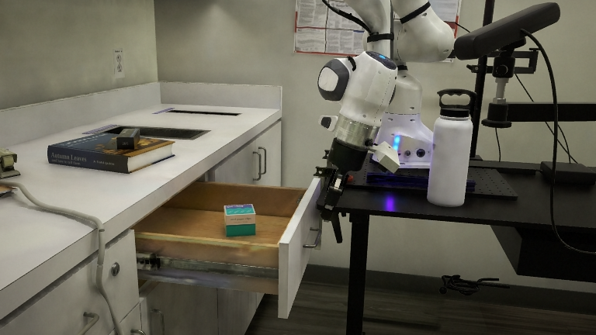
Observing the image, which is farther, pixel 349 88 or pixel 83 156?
pixel 83 156

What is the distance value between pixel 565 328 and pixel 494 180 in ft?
3.722

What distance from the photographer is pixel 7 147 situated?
134.6 centimetres

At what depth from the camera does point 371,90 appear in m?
0.915

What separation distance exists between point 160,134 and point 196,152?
39.2 cm

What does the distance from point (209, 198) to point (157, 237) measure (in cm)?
37.2

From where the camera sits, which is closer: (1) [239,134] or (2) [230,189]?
(2) [230,189]

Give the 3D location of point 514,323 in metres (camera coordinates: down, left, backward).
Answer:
(0.682, -0.942, -2.095)

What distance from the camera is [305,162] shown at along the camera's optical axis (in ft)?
7.383

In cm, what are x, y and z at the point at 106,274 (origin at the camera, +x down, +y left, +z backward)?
(18.8, 33.6, -84.5)

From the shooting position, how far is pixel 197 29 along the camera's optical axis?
218.4cm

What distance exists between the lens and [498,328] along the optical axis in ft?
6.753

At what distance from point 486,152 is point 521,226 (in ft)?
3.522

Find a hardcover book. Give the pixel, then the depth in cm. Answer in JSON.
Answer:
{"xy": [126, 162], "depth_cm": 110.7}

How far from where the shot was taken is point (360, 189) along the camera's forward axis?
1288 mm

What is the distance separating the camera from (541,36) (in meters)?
1.939

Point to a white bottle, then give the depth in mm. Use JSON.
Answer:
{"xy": [452, 190], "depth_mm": 1151}

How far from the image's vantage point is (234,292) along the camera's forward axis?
1.640 m

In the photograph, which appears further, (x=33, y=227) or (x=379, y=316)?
(x=379, y=316)
